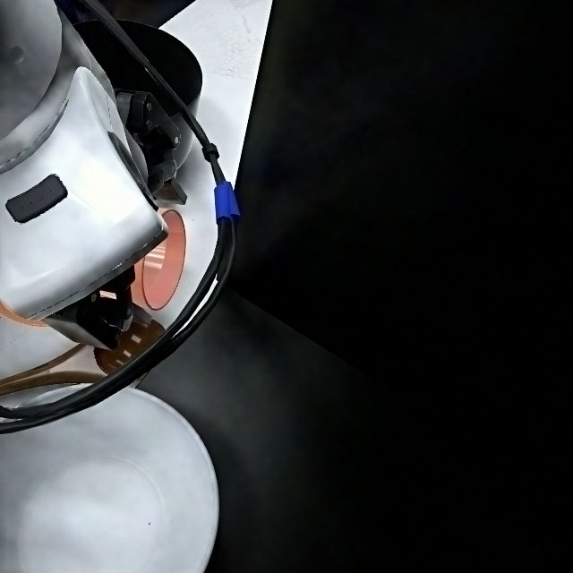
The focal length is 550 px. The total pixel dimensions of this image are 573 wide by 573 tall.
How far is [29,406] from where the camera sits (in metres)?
0.205

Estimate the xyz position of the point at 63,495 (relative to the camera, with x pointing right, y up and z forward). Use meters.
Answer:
(-0.113, -0.106, 0.277)

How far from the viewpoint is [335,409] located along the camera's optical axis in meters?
0.336

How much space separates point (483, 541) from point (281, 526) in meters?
0.119

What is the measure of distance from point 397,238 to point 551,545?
0.705ft

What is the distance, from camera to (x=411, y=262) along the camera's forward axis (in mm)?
257

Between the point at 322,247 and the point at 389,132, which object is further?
the point at 322,247

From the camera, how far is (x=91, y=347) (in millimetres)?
393

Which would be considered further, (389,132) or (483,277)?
(483,277)

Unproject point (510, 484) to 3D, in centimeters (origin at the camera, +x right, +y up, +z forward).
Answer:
(13.7, -12.1, 33.5)

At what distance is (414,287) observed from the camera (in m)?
0.269

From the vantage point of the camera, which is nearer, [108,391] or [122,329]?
[108,391]

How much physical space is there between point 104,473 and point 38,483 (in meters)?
0.032

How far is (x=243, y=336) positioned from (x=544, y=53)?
0.771 feet

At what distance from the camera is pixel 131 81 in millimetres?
515

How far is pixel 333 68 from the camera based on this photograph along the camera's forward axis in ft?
0.672

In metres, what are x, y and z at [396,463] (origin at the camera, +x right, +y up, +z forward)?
(0.065, -0.106, 0.327)

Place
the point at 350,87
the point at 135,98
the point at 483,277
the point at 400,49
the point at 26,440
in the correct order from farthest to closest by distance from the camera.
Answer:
the point at 135,98 → the point at 26,440 → the point at 483,277 → the point at 350,87 → the point at 400,49

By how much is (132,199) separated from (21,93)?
47mm

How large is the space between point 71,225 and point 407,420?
9.36 inches

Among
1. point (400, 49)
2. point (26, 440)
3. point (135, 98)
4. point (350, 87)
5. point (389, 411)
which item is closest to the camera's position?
point (400, 49)

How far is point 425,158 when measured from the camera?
21.2cm

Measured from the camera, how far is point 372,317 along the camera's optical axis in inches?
11.96
